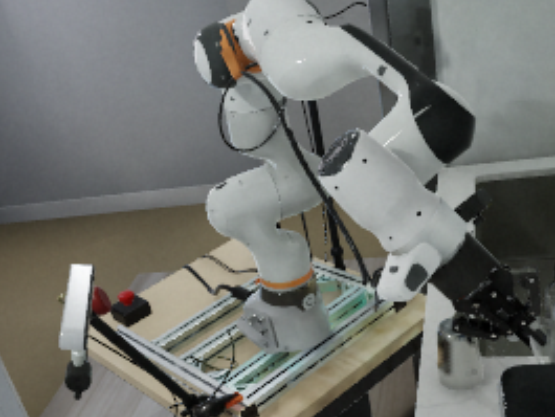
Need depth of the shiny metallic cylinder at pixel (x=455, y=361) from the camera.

1.13 meters

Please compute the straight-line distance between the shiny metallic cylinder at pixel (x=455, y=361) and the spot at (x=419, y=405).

0.09 meters

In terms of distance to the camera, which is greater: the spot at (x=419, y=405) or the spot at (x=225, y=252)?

the spot at (x=225, y=252)

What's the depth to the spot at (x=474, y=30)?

1.77 meters

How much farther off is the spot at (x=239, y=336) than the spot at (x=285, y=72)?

0.64 meters

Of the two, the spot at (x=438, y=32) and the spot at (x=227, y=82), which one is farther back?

the spot at (x=438, y=32)

